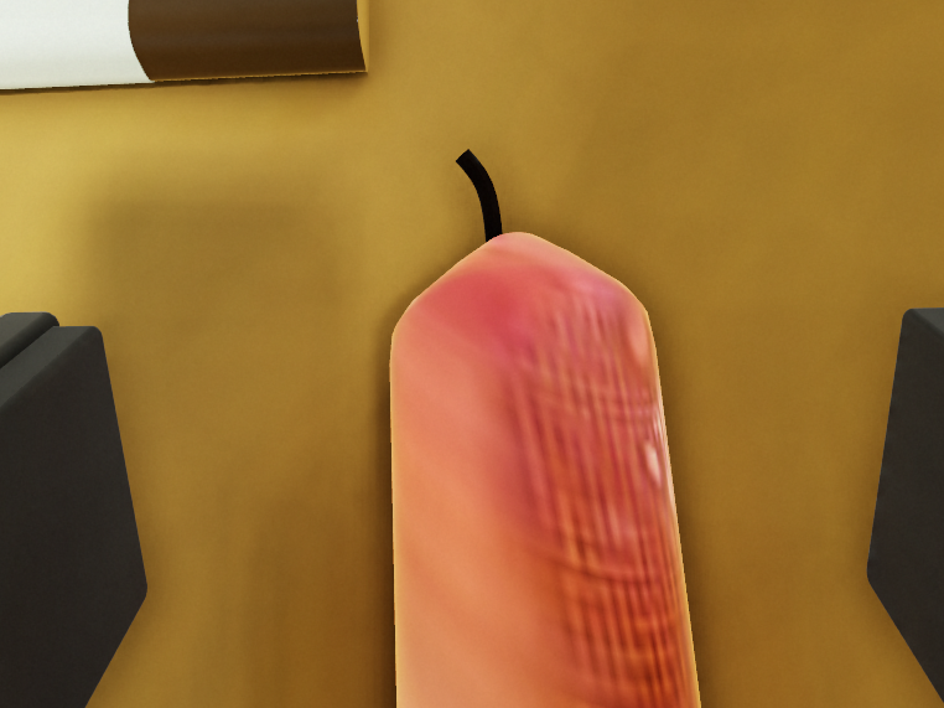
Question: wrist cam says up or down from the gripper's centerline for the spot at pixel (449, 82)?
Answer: up

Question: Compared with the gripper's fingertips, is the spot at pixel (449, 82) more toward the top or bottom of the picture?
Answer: top

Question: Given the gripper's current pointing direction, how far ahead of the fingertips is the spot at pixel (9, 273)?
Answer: 4.8 cm

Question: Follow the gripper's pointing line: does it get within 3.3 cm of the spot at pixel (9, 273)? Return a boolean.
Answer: false

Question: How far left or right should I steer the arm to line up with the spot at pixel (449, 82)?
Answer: left: 0.6 cm

